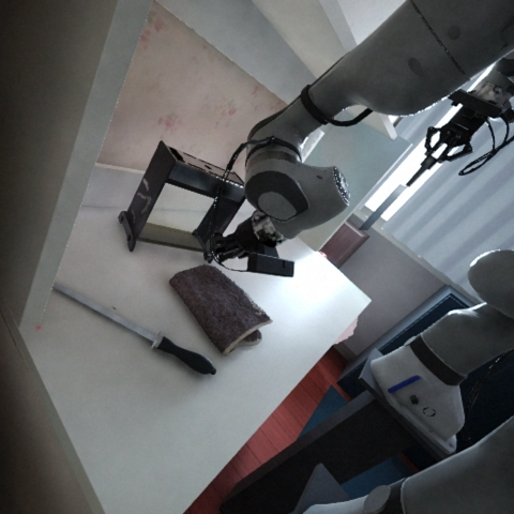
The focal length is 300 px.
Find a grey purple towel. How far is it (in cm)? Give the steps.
Location: (243, 320)
Opposite edges: (194, 267), (252, 345)
Span in the image = √((252 − 194)² + (345 − 267)²) = 97 px
Physical span ≈ 19.6 cm
Distance = focal length × physical span ÷ span in the image = 300 × 19.6 ÷ 97 = 60.6 cm
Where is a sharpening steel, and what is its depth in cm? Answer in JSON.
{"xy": [181, 354], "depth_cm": 46.3}
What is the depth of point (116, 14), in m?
0.218
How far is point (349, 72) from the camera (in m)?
0.370
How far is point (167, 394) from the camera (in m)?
0.419
